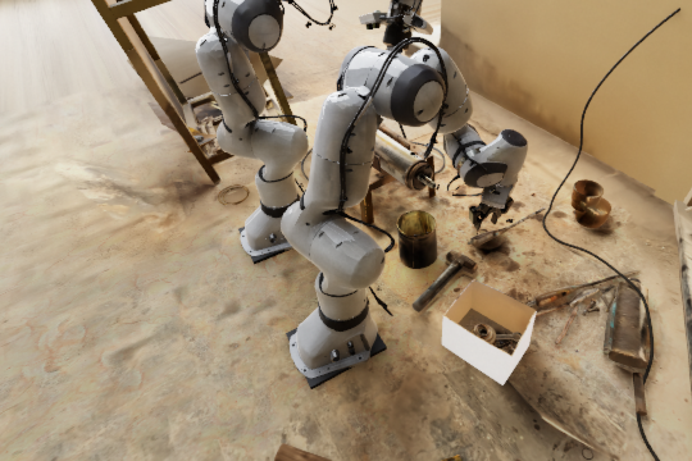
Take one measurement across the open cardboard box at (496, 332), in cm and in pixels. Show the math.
Physical size ≈ 20.9 cm
Edge pixels: (452, 304), (525, 351)
Size in pixels = √((525 − 452)² + (351 − 304)²) = 87 px
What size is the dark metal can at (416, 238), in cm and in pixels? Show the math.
Physical size ≈ 17.1 cm
Edge pixels: (416, 210), (418, 268)
Size in pixels = √((418 − 416)² + (268 − 210)²) = 58 px
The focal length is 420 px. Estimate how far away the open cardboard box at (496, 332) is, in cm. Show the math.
Distance = focal length × physical size ÷ size in pixels = 420 × 20.9 ÷ 87 = 100.9 cm
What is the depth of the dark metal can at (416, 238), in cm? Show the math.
Distance = focal length × physical size ÷ size in pixels = 420 × 17.1 ÷ 58 = 123.8 cm
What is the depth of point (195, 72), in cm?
191.0
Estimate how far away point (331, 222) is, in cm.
82.3
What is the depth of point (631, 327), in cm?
103.6
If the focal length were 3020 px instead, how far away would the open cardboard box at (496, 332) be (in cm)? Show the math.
Distance = focal length × physical size ÷ size in pixels = 3020 × 20.9 ÷ 87 = 725.5 cm
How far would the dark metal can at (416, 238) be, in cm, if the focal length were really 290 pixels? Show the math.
Distance = focal length × physical size ÷ size in pixels = 290 × 17.1 ÷ 58 = 85.5 cm
